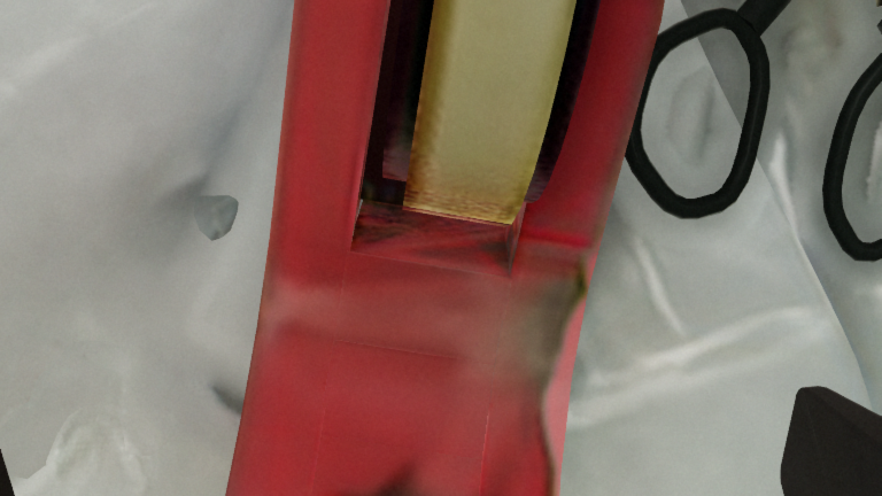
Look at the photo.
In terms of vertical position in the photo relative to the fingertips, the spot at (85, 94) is further up.
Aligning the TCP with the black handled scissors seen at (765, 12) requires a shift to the right.
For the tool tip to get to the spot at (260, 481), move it 0.02 meters to the left, 0.05 meters down and 0.04 meters forward.
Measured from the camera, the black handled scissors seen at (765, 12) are 0.23 meters away.
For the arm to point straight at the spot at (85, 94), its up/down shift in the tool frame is 0.01 meters down.
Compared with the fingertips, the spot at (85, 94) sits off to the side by 0.07 meters to the left.
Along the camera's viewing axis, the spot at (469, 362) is 0.20 meters out.
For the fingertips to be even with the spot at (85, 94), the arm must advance 0.13 meters.
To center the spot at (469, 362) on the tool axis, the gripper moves 0.01 meters to the right and 0.04 meters down.
